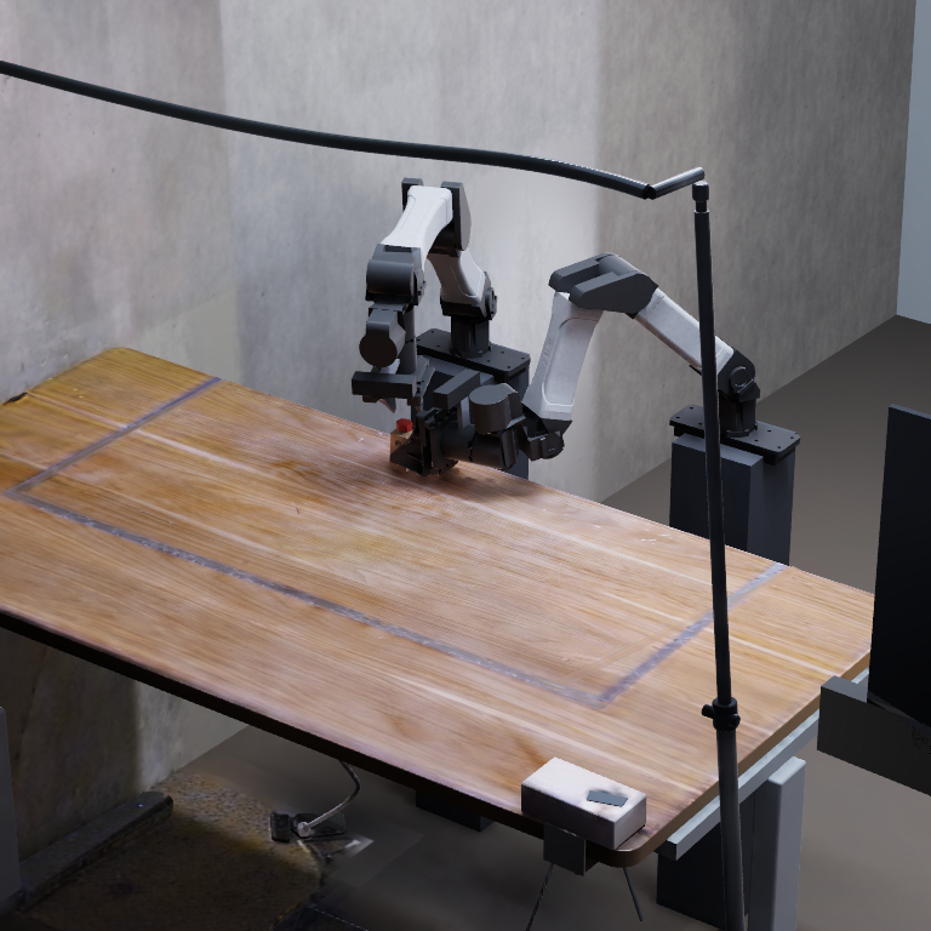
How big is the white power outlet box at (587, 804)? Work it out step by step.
Actual span ≈ 15.3 cm
Edges: (526, 779), (643, 827)
Span in the image = √((643 − 526)² + (827 − 779)²) = 126 px
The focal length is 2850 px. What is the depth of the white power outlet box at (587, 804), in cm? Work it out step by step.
Depth = focal length × actual span / span in the image = 2850 × 15.3 / 126 = 346.1 cm
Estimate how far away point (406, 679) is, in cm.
377.1
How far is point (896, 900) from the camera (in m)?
4.80
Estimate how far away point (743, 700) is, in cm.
372.3
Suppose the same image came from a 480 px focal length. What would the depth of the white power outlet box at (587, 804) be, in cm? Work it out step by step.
Depth = focal length × actual span / span in the image = 480 × 15.3 / 126 = 58.3 cm
